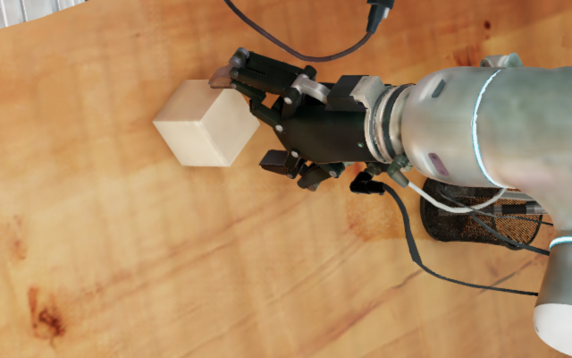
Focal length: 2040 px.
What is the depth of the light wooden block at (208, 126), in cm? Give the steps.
Real size: about 8.6 cm
Edge pixels: (170, 97), (240, 151)
Apparent size = sqrt((240 - 170)^2 + (151 - 97)^2) = 88 px
Depth = focal length * real size / apparent size = 2040 * 8.6 / 88 = 199.4 cm
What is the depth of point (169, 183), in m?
1.937
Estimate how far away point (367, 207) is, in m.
2.152
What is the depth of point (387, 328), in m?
2.180
